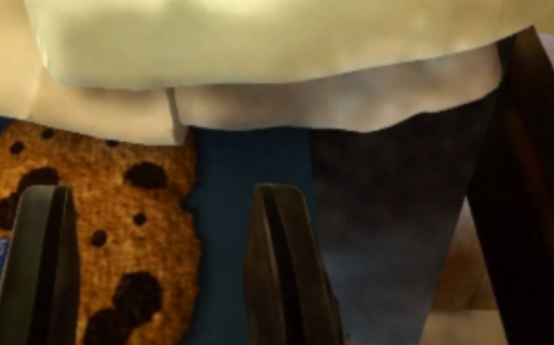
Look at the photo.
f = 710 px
Roughly how far is point [149, 207] from point [358, 186] in the actual scene, in cm? Number only.

9.7

Work out how far point [269, 305] is from the camera's viewpoint. Measure in cm. Number only.

8.9

As seen in the photo, which lies farther from the camera: point [149, 207] or point [540, 4]?

point [149, 207]

Say how much deeper point [358, 186] sits than point [93, 291]. Measure in cm. Number only.

9.4

Is point [37, 218] at less than 18 cm from the camera? Write 1 for yes and 0 for no.

1

At what distance from the camera does point [39, 276] appear, in cm? Number only.

8.1

What is the direct line distance between point [269, 305] and point [93, 291], in cm? Number only.

9.9

